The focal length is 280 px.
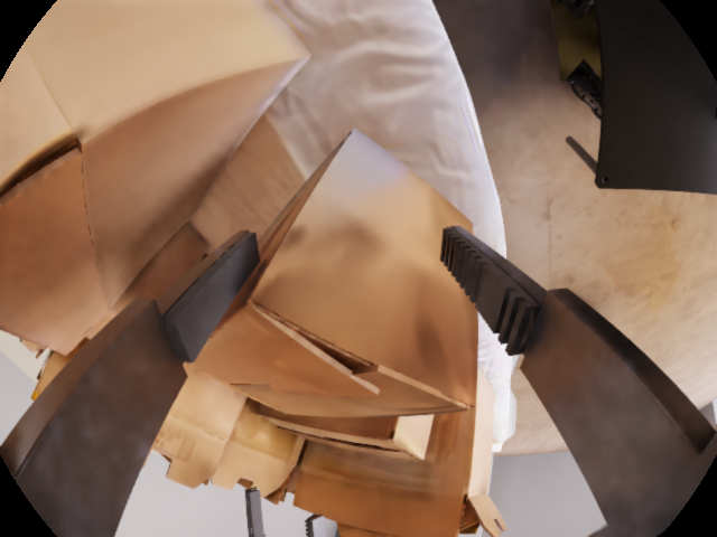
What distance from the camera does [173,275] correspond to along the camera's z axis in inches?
8.55

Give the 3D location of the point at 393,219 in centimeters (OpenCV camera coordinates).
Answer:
(1.6, -2.1, 12.0)

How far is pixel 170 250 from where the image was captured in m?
0.219

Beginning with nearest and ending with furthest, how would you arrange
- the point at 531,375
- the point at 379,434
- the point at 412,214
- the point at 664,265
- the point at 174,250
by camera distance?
the point at 531,375 → the point at 412,214 → the point at 379,434 → the point at 174,250 → the point at 664,265

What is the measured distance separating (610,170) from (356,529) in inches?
25.49

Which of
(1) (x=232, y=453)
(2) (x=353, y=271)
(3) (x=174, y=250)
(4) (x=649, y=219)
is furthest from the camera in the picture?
(4) (x=649, y=219)

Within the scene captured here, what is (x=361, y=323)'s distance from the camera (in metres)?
0.085

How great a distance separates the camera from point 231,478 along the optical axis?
236 millimetres

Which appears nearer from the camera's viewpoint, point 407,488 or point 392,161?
point 392,161

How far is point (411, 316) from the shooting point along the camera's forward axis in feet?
0.322

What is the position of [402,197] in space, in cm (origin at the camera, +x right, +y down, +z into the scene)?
(2.2, -3.5, 13.4)

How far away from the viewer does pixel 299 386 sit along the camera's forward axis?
0.370 ft

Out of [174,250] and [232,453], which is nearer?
[174,250]

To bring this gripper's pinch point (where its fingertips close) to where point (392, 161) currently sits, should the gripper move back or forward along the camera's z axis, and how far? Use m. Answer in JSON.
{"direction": "forward", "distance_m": 0.052}

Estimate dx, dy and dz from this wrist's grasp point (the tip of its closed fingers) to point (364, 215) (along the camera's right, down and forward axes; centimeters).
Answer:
(0.5, -1.3, 1.5)

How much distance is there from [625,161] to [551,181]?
16.51 inches

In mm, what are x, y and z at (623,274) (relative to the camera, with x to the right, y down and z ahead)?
(1114, 26, 794)

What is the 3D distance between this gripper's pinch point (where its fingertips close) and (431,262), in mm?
44

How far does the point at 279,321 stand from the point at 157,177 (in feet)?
0.256

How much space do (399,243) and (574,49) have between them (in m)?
0.613

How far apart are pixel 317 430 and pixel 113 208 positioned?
23.6 centimetres

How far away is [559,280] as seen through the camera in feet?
3.038

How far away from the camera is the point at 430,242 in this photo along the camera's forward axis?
0.422 feet

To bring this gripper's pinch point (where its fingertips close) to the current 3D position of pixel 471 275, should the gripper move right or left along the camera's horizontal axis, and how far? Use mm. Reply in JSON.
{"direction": "right", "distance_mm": 33}

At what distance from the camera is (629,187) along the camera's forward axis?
0.314m

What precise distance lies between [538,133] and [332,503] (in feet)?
2.987

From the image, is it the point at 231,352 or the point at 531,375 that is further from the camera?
the point at 231,352
